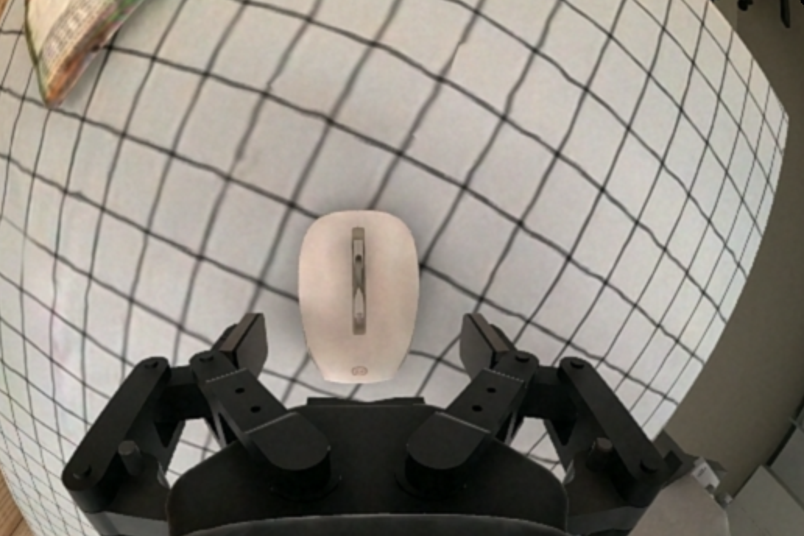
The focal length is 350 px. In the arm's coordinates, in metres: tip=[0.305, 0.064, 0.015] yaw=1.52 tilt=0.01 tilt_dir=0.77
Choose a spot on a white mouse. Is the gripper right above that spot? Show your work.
White mouse: pixel (337, 282)
Spot straight below the gripper: (363, 320)
Offset right in the picture ≈ -0.012 m
Offset up in the picture ≈ 0.017 m
Picture right, in the arm's axes = (cos(yaw), sin(yaw)) = (cos(1.52), sin(1.52)) = (0.051, 0.999)
Picture up, in the arm's axes = (-sin(yaw), cos(yaw)) = (-0.999, 0.051)
Move = offset right × picture right + offset up × picture up = -0.012 × (0.051, 0.999) + 0.017 × (-0.999, 0.051) = (-0.018, -0.011) m
Goal = tip + move = (0.305, 0.064) + (-0.018, -0.011) = (0.287, 0.053) m
Length of the move = √((-0.018)² + (-0.011)²) = 0.021 m
Lined up (within 0.02 m)? 0.021 ≥ 0.02, so no
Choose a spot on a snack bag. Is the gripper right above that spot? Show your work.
Snack bag: pixel (89, 22)
Spot straight below the gripper: (363, 320)
Offset right in the picture ≈ -0.148 m
Offset up in the picture ≈ 0.165 m
Picture right, in the arm's axes = (cos(yaw), sin(yaw)) = (cos(1.52), sin(1.52)) = (0.051, 0.999)
Picture up, in the arm's axes = (-sin(yaw), cos(yaw)) = (-0.999, 0.051)
Move = offset right × picture right + offset up × picture up = -0.148 × (0.051, 0.999) + 0.165 × (-0.999, 0.051) = (-0.172, -0.139) m
Goal = tip + move = (0.305, 0.064) + (-0.172, -0.139) = (0.133, -0.075) m
Length of the move = √((-0.172)² + (-0.139)²) = 0.221 m
Lined up (within 0.02 m)? 0.221 ≥ 0.02, so no
